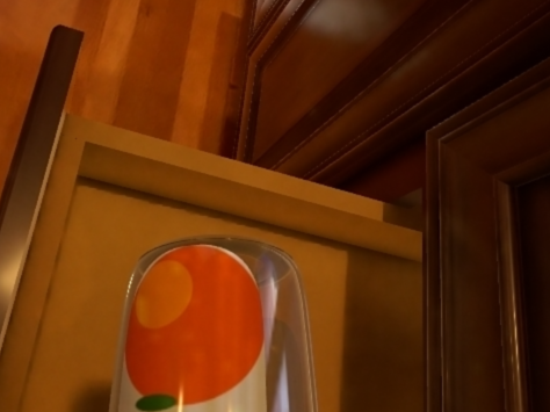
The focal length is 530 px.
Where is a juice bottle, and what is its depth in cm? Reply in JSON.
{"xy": [244, 339], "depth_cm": 13.5}
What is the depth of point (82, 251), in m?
0.378
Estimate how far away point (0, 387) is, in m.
0.281
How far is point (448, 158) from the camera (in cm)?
32.8
